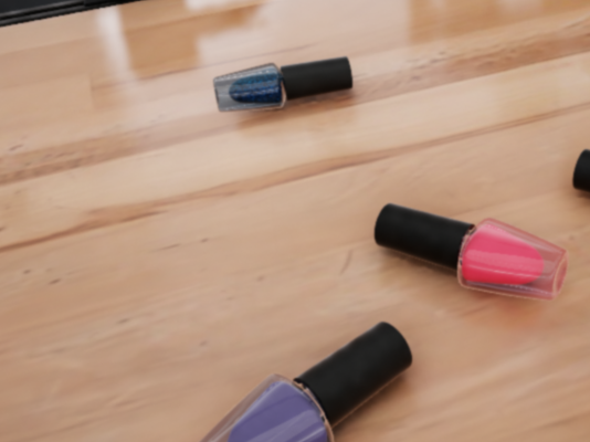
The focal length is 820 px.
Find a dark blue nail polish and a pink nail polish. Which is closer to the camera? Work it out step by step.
Dark blue nail polish: at (255, 80), depth ≈ 36.2 cm
Pink nail polish: at (522, 253), depth ≈ 24.9 cm
Depths: 24.9 < 36.2
Closer to the camera: pink nail polish
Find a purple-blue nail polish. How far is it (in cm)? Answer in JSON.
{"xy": [254, 432], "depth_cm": 20.2}
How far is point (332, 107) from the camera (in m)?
0.370
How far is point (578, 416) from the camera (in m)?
0.218
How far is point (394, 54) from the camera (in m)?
0.410
